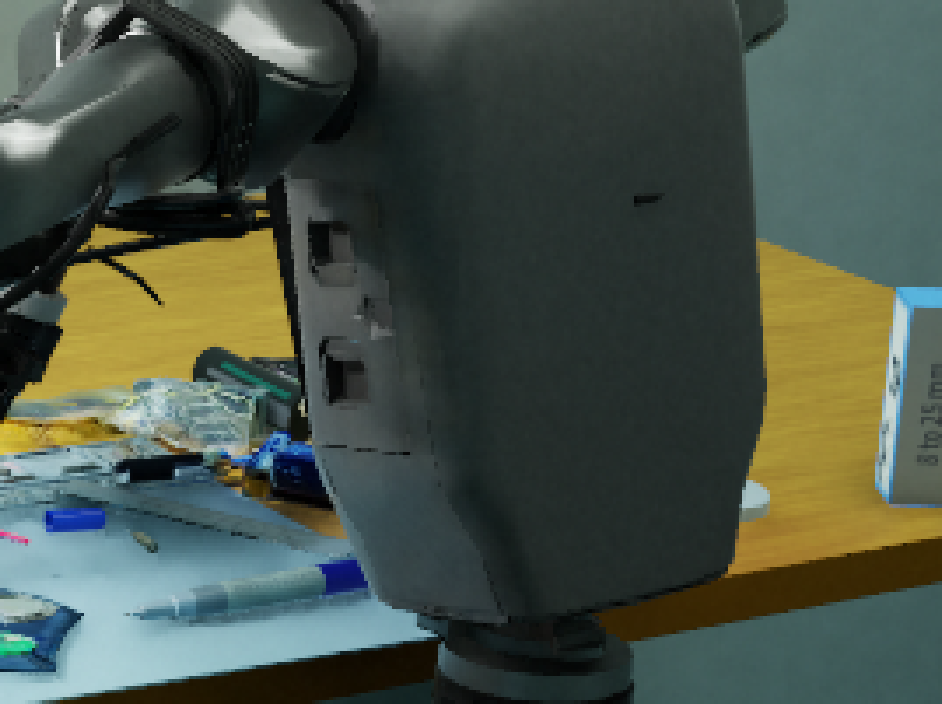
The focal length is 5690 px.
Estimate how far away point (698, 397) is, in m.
2.479
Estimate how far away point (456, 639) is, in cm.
251.7
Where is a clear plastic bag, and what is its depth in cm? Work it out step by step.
Position in the image: (190, 418)
Edges: (112, 408), (265, 422)
Apparent size = sqrt((265 - 112)**2 + (422 - 408)**2) = 154 px
Actual size ~ 8.0 cm
Depth = focal length * actual size / apparent size = 5690 * 8.0 / 154 = 295.6 cm
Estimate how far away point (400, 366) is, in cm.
242.5
